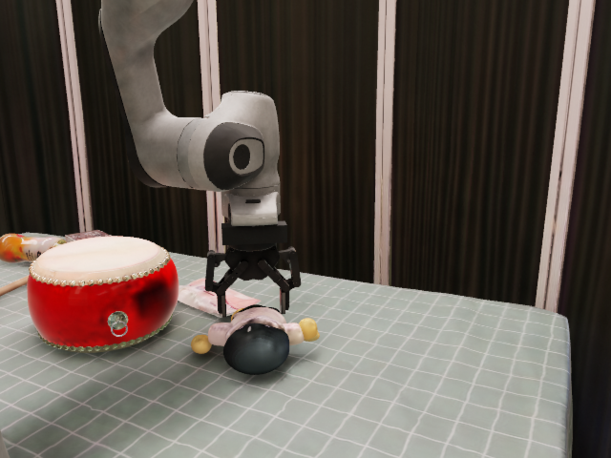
What's the depth of the red drum at (70, 305) in this frame? No need to be exact. Answer: 79 cm
What is the width of the red drum at (70, 305)? No need to be exact. Answer: 23 cm
Now find how far the red drum at (70, 305) is from the wooden drumstick at (12, 285). No need to be exact. Answer: 39 cm
Estimate depth: the wooden drumstick at (12, 285). No need to be exact. Answer: 110 cm
